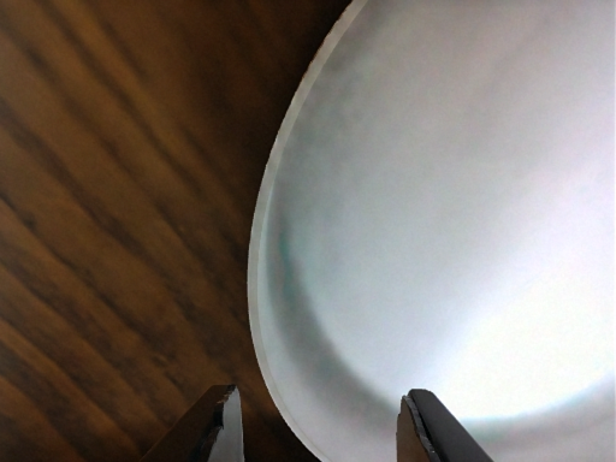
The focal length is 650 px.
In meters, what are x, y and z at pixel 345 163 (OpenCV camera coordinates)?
(0.009, -0.016, 0.151)

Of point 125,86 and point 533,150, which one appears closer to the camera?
point 125,86

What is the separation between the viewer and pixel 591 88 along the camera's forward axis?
0.162 metres

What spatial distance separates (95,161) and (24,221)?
0.020m

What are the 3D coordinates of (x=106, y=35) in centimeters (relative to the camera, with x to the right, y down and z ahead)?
(-3.9, -3.8, 12.7)

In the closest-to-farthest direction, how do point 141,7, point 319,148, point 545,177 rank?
point 141,7, point 319,148, point 545,177

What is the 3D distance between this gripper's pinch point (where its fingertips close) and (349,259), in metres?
0.071

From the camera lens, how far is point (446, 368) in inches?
7.60

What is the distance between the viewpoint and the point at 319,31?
0.458 feet

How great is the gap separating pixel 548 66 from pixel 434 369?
9.0cm

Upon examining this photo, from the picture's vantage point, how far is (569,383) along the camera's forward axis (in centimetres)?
21.4

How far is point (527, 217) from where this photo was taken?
0.574 ft

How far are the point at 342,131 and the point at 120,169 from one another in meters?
0.049

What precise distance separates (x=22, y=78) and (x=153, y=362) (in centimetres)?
7.6

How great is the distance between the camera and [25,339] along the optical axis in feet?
0.501

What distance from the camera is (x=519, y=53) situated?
0.496ft

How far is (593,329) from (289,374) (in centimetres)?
10.3

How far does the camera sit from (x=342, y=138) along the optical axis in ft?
0.486

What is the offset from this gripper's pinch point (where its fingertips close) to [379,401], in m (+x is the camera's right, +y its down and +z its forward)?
(0.019, 0.022, 0.095)

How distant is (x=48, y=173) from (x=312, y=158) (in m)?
0.057

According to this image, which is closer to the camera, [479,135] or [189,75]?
[189,75]

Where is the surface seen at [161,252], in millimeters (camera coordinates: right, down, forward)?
(-34, 5, 153)

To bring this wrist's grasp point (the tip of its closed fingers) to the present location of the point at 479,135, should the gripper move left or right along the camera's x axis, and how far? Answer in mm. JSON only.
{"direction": "right", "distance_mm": 40}

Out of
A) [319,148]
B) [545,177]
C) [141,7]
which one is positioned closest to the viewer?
[141,7]

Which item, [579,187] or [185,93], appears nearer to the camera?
[185,93]

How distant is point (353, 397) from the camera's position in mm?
187

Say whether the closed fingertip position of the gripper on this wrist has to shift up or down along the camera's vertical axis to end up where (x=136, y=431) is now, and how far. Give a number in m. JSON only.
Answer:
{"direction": "down", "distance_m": 0.026}
